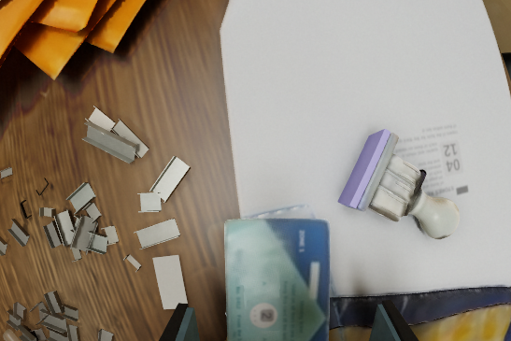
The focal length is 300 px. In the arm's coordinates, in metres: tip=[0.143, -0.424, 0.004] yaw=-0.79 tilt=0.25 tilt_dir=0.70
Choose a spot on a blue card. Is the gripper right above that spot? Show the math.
Blue card: pixel (270, 255)
Where the gripper would land: (279, 292)
Offset right in the picture ≈ -0.005 m
Offset up in the picture ≈ 0.023 m
Picture right, in the arm's axes = (cos(yaw), sin(yaw)) = (cos(-0.79), sin(-0.79)) = (0.704, -0.710)
Picture up, in the arm's axes = (-sin(yaw), cos(yaw)) = (0.710, 0.704)
Move = offset right × picture right + offset up × picture up = -0.005 × (0.704, -0.710) + 0.023 × (0.710, 0.704) = (0.013, 0.020) m
Goal = tip + move = (0.143, -0.424) + (0.013, 0.020) = (0.156, -0.404) m
Distance to move = √(0.013² + 0.020²) = 0.024 m
Lined up (within 0.02 m)? 0.024 ≥ 0.02, so no
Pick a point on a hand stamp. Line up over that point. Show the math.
Hand stamp: pixel (387, 194)
Where the gripper would land: (279, 292)
Offset right in the picture ≈ 0.057 m
Offset up in the picture ≈ 0.059 m
Picture right, in the arm's axes = (cos(yaw), sin(yaw)) = (cos(-0.79), sin(-0.79)) = (0.704, -0.710)
Picture up, in the arm's axes = (-sin(yaw), cos(yaw)) = (0.710, 0.704)
Move = offset right × picture right + offset up × picture up = 0.057 × (0.704, -0.710) + 0.059 × (0.710, 0.704) = (0.082, 0.001) m
Goal = tip + move = (0.143, -0.424) + (0.082, 0.001) = (0.225, -0.423) m
Distance to move = √(0.082² + 0.001²) = 0.082 m
Lined up to begin with (within 0.02 m)? 0.082 ≥ 0.02, so no
